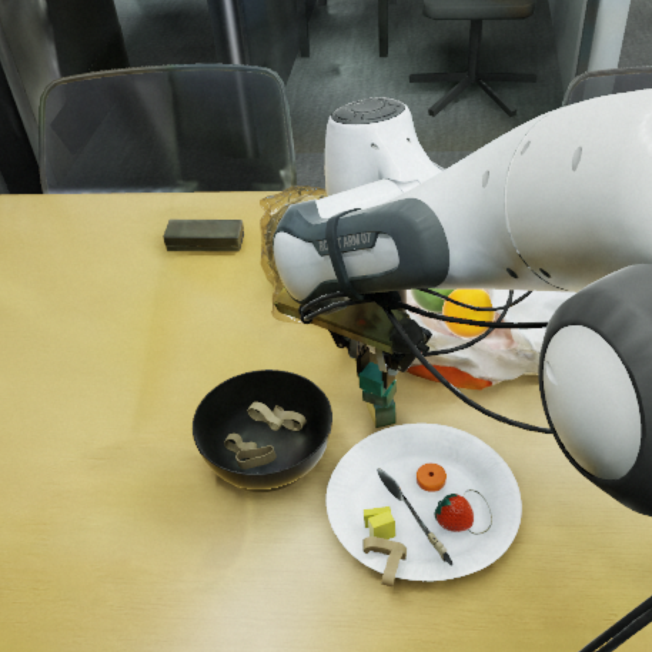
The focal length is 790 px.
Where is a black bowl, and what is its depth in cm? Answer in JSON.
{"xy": [223, 411], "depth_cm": 101.8}
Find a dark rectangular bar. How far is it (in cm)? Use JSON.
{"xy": [184, 230], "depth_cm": 131.3}
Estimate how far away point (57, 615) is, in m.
0.864
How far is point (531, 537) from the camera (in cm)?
90.2
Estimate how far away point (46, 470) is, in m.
1.008
